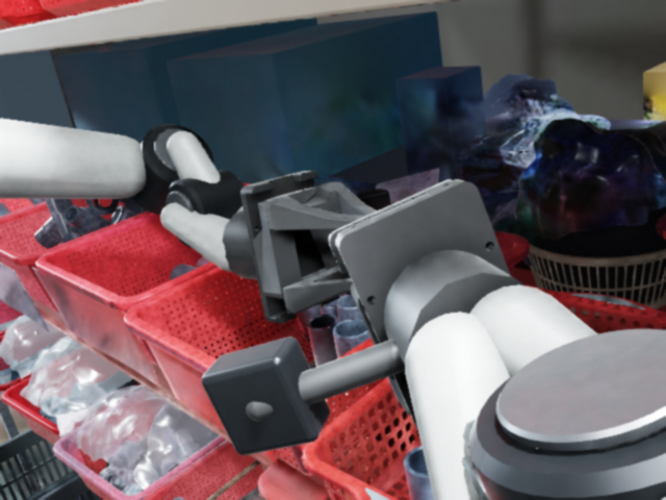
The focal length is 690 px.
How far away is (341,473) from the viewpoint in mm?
479

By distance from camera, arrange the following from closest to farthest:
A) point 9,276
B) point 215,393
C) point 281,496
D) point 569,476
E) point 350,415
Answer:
1. point 569,476
2. point 215,393
3. point 350,415
4. point 281,496
5. point 9,276

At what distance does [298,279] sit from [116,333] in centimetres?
40.1

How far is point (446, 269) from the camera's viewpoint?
27.0 cm

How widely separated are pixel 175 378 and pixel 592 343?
589 mm

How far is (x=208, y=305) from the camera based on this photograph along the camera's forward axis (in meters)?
0.769

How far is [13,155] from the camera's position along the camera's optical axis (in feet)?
1.675

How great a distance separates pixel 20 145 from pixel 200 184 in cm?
13.6

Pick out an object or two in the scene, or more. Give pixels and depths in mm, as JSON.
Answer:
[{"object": "red basket", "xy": [318, 467], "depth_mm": 490}]

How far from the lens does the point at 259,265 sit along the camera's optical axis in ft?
1.611

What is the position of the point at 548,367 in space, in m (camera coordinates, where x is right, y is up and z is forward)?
(0.052, -0.028, 0.165)

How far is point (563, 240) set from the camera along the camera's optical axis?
2.458ft

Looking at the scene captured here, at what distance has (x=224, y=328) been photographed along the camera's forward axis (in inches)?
30.73

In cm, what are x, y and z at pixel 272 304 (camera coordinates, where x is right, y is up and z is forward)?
(-4.4, -4.0, 50.2)

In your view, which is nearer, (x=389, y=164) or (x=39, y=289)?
(x=39, y=289)

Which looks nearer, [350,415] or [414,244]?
[414,244]

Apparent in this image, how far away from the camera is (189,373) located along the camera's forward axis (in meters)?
0.654

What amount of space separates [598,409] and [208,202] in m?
0.444
